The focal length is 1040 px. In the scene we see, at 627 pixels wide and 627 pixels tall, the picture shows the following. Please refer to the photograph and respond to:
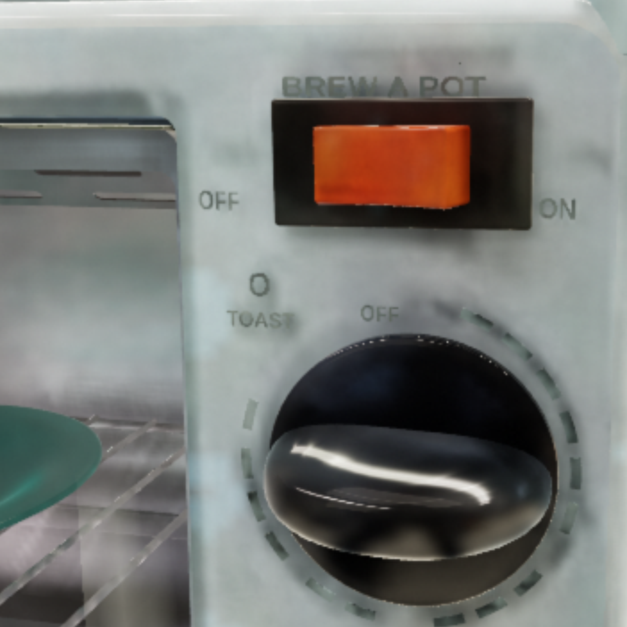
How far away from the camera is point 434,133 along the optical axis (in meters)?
0.115

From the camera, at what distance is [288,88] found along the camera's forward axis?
126 mm

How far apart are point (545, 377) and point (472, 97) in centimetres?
3.5

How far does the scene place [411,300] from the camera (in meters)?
0.127

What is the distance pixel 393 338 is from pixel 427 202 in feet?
0.061

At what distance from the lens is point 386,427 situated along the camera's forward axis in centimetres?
12.9

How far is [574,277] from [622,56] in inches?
1.03

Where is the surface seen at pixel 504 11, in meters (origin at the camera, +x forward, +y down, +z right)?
(0.116, -0.035, 0.022)

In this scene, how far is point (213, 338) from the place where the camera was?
0.136 meters

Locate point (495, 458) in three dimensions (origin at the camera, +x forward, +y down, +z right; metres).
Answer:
(0.122, 0.017, 0.022)

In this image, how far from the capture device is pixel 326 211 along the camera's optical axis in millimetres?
126

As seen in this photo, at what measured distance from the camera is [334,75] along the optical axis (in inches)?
4.87

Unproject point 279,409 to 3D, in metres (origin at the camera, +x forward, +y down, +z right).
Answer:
(0.134, 0.012, -0.004)

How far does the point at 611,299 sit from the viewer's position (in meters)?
0.119

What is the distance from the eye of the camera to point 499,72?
118mm

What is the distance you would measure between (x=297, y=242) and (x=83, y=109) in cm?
3.2
